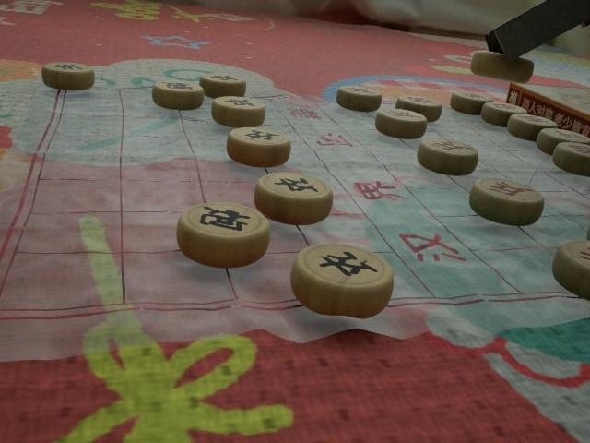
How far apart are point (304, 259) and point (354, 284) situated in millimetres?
17

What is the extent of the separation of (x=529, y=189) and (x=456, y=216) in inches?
1.28

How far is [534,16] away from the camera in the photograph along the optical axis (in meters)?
0.27

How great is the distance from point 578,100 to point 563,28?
0.17 m

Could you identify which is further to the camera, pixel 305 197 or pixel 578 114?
pixel 578 114

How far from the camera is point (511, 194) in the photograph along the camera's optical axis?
24.1 centimetres

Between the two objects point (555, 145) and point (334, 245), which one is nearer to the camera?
point (334, 245)

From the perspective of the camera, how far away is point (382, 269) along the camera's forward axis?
17.1cm

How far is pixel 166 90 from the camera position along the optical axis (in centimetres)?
33.2

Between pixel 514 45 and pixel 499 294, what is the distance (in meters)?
0.14

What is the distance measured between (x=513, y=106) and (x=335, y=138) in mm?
149

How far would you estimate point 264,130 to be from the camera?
282mm

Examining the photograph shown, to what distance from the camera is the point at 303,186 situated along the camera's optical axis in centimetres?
22.2

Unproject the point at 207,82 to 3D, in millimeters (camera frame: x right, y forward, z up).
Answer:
(-52, 367, 82)

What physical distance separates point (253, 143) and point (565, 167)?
6.48 inches

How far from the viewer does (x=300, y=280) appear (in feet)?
0.54

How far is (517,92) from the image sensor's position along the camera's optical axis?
44.5cm

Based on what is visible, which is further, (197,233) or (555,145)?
(555,145)

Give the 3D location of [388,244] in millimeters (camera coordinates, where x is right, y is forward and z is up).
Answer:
(32, 214, -8)

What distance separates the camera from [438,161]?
0.28 m

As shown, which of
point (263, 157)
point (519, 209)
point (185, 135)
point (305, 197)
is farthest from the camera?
point (185, 135)

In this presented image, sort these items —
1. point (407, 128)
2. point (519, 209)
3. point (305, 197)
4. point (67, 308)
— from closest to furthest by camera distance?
1. point (67, 308)
2. point (305, 197)
3. point (519, 209)
4. point (407, 128)

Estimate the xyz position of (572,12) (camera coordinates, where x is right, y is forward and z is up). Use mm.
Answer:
(119, 265, 89)
